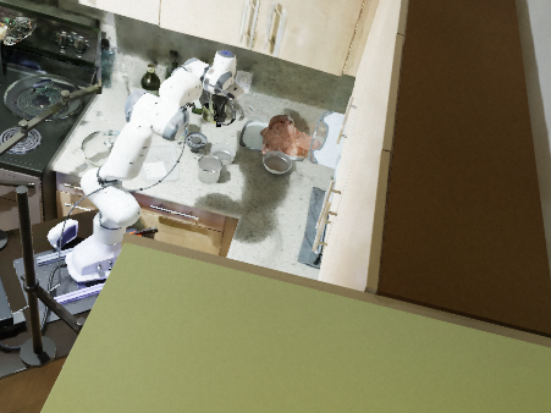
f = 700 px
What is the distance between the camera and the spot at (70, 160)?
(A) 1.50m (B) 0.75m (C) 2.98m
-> (C) 2.98m
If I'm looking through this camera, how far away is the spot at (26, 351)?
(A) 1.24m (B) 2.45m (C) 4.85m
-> (B) 2.45m
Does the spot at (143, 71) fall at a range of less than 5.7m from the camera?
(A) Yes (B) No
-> (A) Yes
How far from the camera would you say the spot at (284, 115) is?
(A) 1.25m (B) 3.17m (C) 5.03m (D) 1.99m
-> (B) 3.17m
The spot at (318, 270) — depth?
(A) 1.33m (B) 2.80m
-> (B) 2.80m
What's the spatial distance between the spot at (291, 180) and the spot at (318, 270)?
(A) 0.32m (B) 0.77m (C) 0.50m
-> (C) 0.50m
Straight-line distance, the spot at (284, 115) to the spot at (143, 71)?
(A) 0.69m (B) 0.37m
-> (A) 0.69m
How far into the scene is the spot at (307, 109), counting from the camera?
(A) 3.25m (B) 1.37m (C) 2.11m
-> (A) 3.25m
